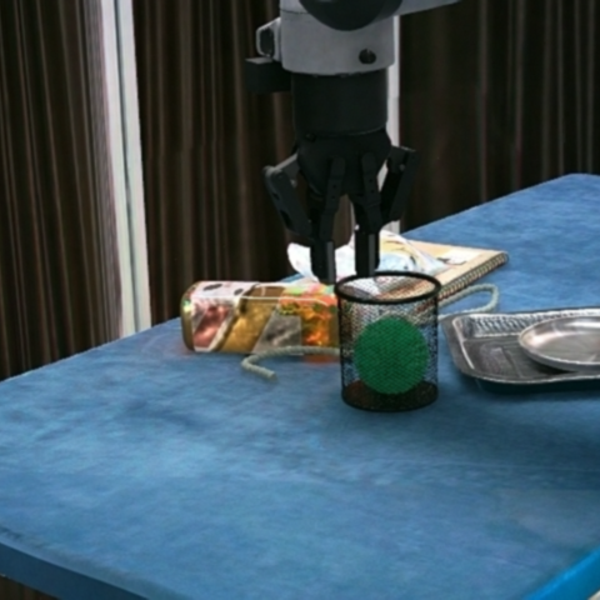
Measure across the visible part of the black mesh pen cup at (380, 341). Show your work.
True span ≈ 8.1 cm
Endpoints: (338, 341), (437, 341)
Span in the image = 437 − 338 = 99 px
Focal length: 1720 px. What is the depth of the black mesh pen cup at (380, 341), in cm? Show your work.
Depth = focal length × true span / span in the image = 1720 × 8.1 / 99 = 140.7 cm
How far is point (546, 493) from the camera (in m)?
1.239
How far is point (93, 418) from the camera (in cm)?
142.8
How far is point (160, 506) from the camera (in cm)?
124.6
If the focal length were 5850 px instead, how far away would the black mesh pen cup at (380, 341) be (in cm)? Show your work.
Depth = focal length × true span / span in the image = 5850 × 8.1 / 99 = 478.6 cm
